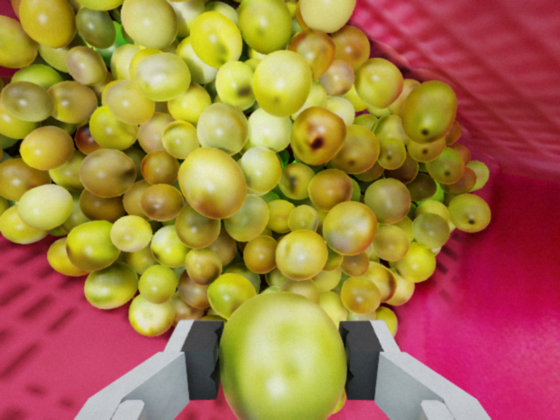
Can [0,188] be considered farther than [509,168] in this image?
No

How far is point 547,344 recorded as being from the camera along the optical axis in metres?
0.21

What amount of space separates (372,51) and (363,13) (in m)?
0.05

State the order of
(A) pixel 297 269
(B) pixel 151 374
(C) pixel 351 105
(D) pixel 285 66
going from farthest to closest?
(C) pixel 351 105 > (A) pixel 297 269 > (D) pixel 285 66 > (B) pixel 151 374

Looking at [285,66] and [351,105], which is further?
[351,105]

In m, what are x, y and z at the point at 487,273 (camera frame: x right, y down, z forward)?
(0.194, 0.059, 0.283)

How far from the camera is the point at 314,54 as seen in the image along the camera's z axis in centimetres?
21.7

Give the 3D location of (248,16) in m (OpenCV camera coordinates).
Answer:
(-0.022, -0.140, 0.219)

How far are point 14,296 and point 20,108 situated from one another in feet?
0.46

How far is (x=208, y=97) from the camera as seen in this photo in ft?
0.79

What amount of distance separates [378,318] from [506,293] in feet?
0.37

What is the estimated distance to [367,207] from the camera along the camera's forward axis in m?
0.24

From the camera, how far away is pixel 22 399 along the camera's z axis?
0.599 feet

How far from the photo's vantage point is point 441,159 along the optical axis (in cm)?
28.7

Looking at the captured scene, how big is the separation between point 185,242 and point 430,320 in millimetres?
253

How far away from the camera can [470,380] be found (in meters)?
0.24

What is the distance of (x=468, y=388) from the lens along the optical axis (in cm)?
24.0
